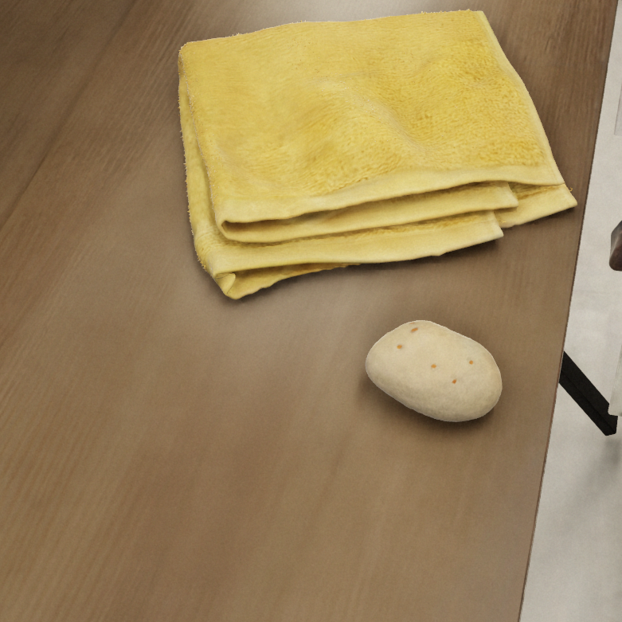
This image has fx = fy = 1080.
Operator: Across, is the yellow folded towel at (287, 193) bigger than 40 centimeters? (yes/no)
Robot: no
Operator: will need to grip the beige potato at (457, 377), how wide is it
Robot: 3.7 centimeters
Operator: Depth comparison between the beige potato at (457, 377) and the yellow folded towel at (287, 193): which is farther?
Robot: the yellow folded towel
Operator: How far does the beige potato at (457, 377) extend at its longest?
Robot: 5.6 centimeters
